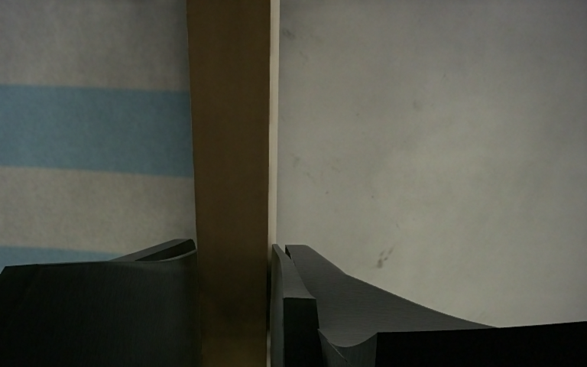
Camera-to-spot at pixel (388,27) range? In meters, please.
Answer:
0.195 m.
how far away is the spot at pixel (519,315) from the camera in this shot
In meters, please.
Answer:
0.243 m.
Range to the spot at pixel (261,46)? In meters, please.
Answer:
0.070 m.
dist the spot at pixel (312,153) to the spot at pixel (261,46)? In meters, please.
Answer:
0.143 m.
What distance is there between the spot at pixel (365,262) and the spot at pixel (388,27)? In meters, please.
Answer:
0.104 m.
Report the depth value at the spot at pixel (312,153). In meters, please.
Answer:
0.213 m.
